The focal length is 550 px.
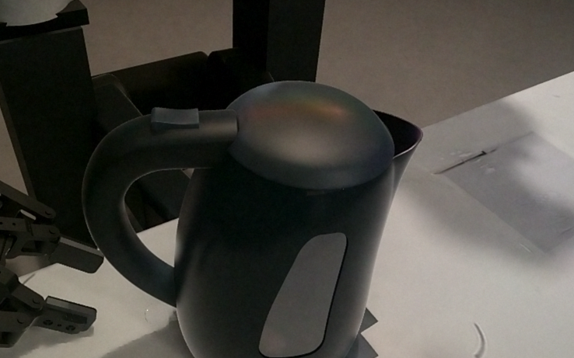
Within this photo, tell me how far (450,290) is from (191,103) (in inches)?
34.76

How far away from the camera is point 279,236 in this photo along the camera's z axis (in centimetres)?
32.5

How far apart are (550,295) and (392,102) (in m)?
1.76

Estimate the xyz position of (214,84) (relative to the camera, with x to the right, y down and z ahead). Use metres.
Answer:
(-0.166, -0.216, 1.243)

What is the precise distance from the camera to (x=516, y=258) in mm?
552

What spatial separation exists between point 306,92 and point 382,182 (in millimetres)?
82

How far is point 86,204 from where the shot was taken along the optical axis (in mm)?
342

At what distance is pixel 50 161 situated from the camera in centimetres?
98.1

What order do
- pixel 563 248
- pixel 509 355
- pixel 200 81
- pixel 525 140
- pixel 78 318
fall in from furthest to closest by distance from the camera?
pixel 200 81
pixel 525 140
pixel 563 248
pixel 509 355
pixel 78 318

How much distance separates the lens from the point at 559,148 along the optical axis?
2.330 feet

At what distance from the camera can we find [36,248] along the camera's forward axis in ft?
1.37

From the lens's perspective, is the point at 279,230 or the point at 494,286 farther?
the point at 494,286

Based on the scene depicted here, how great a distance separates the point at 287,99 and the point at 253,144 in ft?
0.16

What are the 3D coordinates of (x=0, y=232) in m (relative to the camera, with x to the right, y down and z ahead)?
(-0.203, 0.038, 0.383)

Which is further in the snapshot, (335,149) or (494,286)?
(494,286)

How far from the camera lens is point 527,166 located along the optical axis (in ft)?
2.21

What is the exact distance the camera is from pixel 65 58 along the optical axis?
89.1 centimetres
